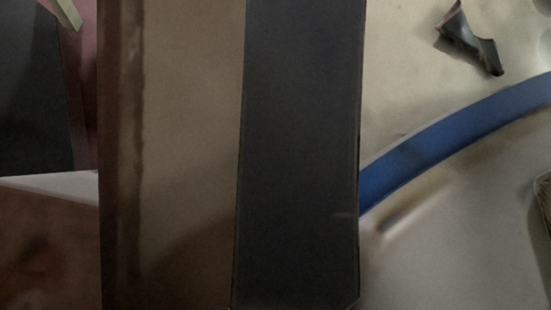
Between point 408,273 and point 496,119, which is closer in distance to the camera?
point 408,273

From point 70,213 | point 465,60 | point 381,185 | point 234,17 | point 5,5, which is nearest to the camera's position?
point 381,185

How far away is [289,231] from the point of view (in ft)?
0.302

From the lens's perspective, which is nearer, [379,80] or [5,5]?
[379,80]

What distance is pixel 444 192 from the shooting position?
4.54 inches

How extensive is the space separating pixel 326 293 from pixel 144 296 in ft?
0.254

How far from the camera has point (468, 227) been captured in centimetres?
11.2

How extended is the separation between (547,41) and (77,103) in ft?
3.527

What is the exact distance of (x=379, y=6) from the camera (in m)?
0.169

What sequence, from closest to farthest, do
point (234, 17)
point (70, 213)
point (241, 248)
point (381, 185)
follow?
point (241, 248)
point (381, 185)
point (234, 17)
point (70, 213)

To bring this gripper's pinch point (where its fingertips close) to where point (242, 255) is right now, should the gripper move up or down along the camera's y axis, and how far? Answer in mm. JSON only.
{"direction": "up", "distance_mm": 23}

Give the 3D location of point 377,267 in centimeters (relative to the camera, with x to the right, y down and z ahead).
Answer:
(2.9, 3.2, 10.6)

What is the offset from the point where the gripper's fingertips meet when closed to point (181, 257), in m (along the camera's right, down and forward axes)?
(-0.037, -0.010, 0.036)

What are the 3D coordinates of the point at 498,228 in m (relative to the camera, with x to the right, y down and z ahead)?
(0.069, 0.023, 0.114)

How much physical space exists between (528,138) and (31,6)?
3.504ft

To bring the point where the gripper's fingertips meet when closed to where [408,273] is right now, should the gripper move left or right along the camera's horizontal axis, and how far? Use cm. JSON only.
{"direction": "right", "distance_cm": 3.7}

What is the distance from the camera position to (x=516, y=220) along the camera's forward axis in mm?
117

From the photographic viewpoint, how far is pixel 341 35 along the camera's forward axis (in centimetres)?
9.3

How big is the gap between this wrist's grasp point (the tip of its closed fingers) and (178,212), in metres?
0.058

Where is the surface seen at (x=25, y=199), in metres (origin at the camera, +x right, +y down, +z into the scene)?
(-0.196, 0.035, 0.289)

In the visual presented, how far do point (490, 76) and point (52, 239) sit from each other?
1.064 ft

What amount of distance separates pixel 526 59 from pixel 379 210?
0.471ft

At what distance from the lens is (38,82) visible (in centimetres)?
88.2

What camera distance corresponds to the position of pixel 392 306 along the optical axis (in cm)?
10.3

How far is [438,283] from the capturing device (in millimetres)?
107

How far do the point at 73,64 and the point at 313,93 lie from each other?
1.130m
